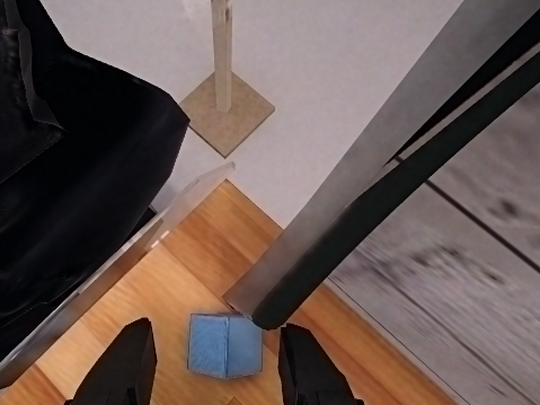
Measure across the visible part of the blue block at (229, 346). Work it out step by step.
Physical size ~ 3.9 cm
Edges: (188, 346), (262, 346)
Apparent size = 262 - 188 = 74 px
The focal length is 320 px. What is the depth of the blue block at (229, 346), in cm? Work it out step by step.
Depth = focal length * physical size / apparent size = 320 * 3.9 / 74 = 16.9 cm
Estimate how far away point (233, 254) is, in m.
0.185
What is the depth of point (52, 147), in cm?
27.9
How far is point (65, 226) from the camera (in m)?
0.361
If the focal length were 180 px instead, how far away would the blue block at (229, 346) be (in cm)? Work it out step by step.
Depth = focal length * physical size / apparent size = 180 * 3.9 / 74 = 9.5 cm
